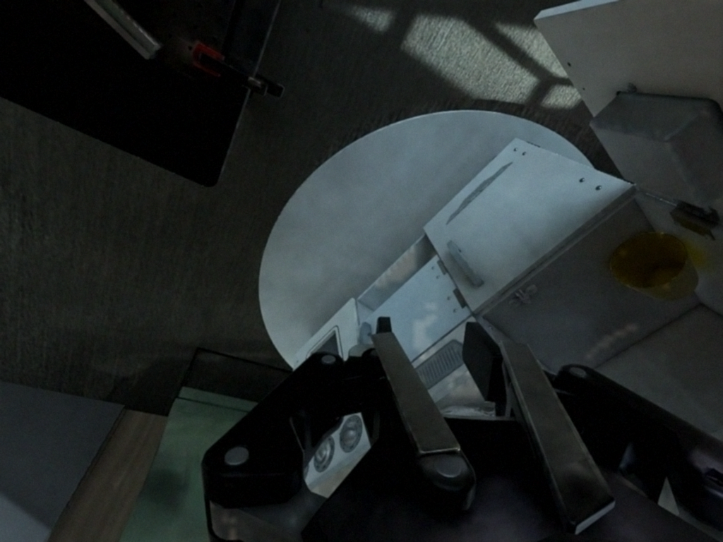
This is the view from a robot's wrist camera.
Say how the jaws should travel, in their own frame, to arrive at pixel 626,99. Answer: 183 millimeters to the right / 147 millimeters up / 147 millimeters forward.
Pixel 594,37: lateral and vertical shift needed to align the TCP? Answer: 143 millimeters to the right / 188 millimeters up.
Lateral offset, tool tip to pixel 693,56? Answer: 168 millimeters to the right.
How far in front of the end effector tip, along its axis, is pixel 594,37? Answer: Approx. 135 millimeters.
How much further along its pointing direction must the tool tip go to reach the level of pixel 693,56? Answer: Approx. 73 millimeters.
